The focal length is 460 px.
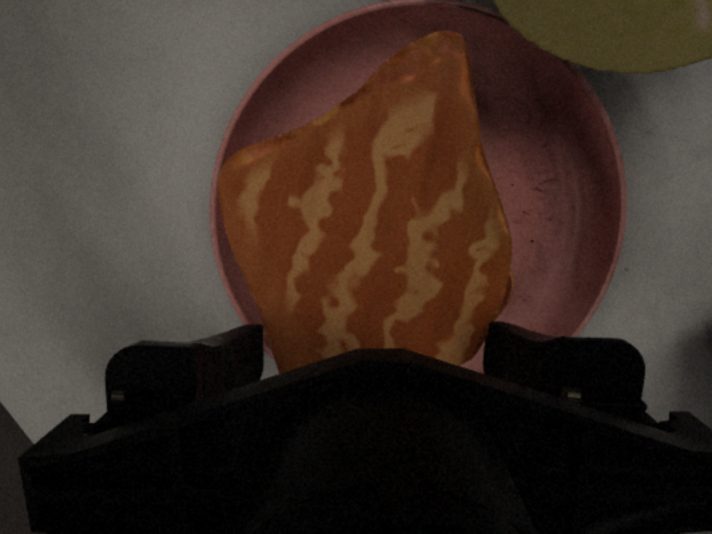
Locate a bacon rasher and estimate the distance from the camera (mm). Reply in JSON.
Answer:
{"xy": [413, 207], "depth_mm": 174}

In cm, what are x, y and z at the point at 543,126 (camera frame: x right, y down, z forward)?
(10.1, -7.6, 24.2)

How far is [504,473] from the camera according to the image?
8.3 centimetres

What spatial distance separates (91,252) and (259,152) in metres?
0.157

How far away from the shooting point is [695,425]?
111 mm

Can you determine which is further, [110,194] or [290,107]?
[110,194]

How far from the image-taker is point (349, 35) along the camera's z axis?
22.3 centimetres

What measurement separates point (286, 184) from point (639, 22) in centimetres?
14.4

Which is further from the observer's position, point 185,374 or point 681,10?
point 681,10

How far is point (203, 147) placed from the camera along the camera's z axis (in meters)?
0.257

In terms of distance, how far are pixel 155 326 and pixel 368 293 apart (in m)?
0.163

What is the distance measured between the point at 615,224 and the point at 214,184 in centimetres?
20.3

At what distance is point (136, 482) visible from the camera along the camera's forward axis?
107 millimetres

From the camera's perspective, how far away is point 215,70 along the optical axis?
9.76 inches

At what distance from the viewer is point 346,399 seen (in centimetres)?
9.2

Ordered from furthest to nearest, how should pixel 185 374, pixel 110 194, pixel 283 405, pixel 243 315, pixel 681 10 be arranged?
pixel 110 194
pixel 243 315
pixel 681 10
pixel 185 374
pixel 283 405

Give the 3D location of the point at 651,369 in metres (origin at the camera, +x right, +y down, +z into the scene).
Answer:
(0.185, 0.064, 0.280)

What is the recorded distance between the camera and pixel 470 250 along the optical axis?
6.97 inches
